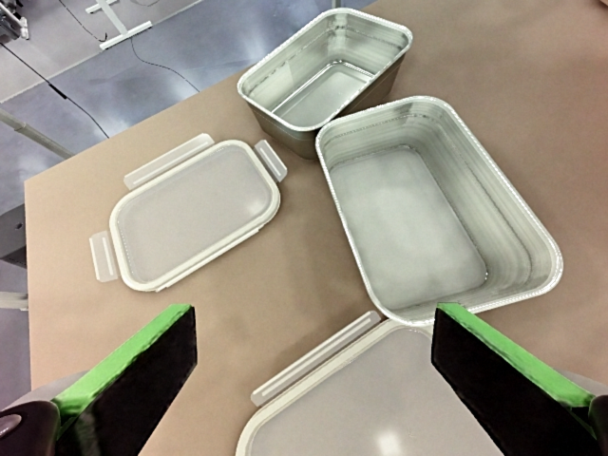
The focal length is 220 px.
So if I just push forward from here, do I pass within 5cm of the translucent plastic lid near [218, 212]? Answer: No
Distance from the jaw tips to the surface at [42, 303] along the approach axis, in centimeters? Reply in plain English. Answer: Around 14.0cm to go.
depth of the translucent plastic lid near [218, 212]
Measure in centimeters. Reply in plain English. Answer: Somewhere near 24.3cm.
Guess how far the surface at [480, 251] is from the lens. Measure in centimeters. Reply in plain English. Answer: I'd estimate 19.8cm.
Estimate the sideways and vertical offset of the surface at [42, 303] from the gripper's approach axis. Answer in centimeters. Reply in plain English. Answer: The gripper should go 29.5cm to the left and 7.0cm down.
